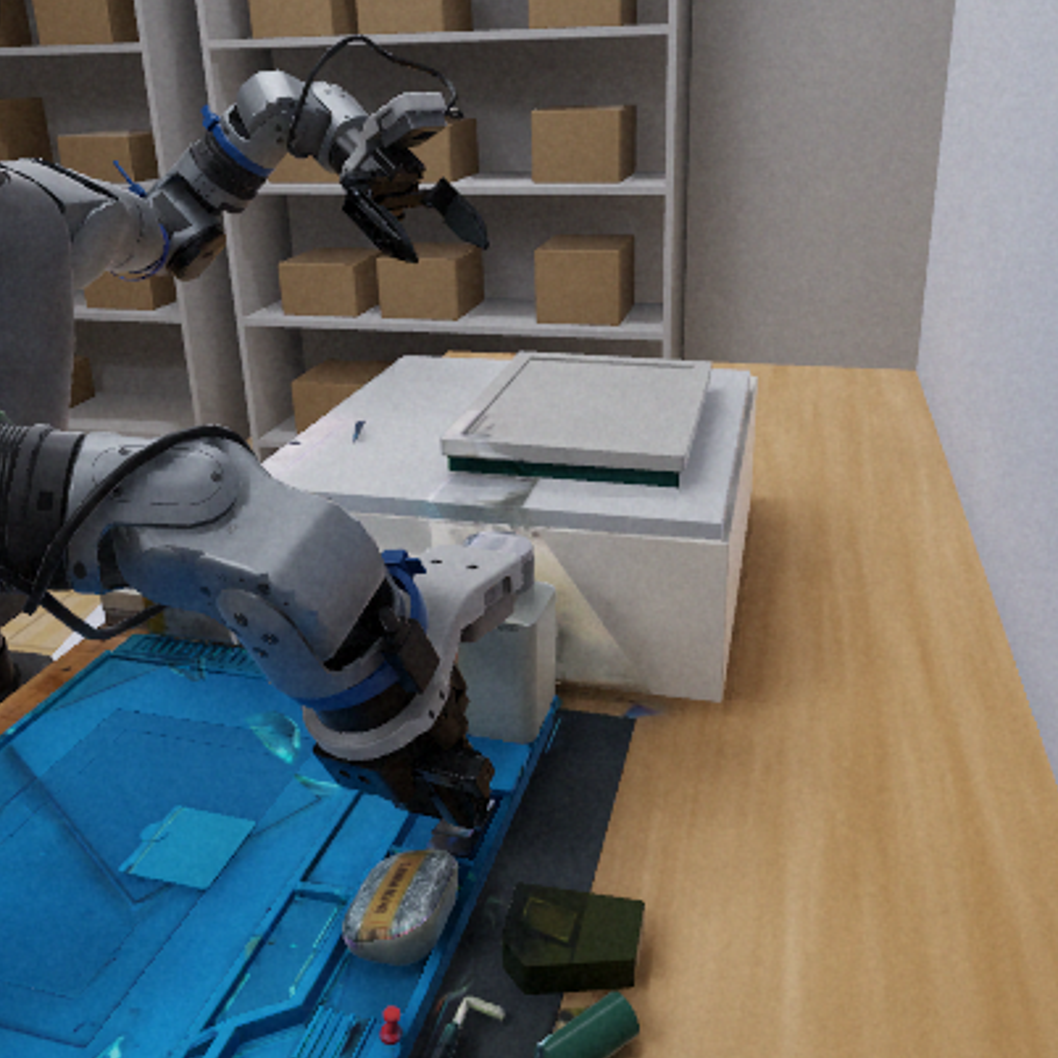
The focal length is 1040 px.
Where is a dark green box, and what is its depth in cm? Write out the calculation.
Position in the image: (551, 938)
Edges: (500, 934), (639, 954)
Apparent size = √((639 - 500)² + (954 - 934)²) = 140 px
Actual size ≈ 5.8 cm
Depth = focal length · actual size / apparent size = 1040 · 5.8 / 140 = 43.1 cm
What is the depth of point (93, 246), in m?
0.725
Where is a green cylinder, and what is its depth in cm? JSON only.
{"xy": [611, 1035], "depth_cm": 39.6}
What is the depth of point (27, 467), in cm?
35.8
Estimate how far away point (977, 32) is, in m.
0.950
